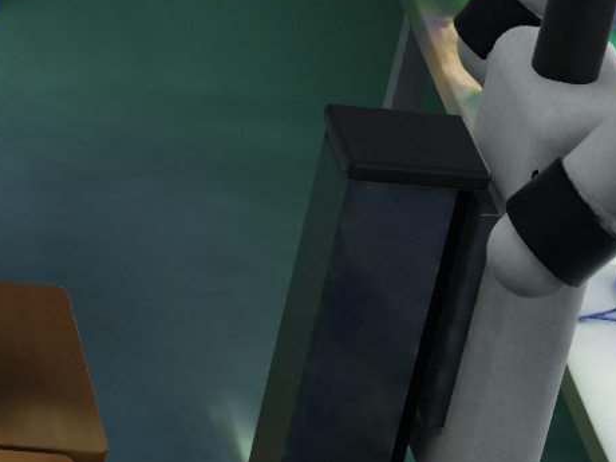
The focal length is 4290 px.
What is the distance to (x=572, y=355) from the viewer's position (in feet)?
14.385

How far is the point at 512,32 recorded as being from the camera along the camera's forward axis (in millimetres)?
3749

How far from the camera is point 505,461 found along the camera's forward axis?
3.784 metres

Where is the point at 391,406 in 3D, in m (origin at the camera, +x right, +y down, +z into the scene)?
(0.074, 0.154, 3.772)

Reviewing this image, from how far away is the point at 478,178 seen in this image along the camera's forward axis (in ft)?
12.033

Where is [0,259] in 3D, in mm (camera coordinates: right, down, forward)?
(-421, 39, 5902)

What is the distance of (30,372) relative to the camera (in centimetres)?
476.9

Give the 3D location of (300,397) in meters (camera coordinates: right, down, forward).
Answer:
(-0.006, 0.145, 3.749)

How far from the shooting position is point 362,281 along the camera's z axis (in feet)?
12.141

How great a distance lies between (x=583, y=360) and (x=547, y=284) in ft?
2.651

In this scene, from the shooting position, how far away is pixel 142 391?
5.665 meters

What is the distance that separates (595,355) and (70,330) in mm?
738

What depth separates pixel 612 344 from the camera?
4.423 meters

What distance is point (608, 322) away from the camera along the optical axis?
4465 mm
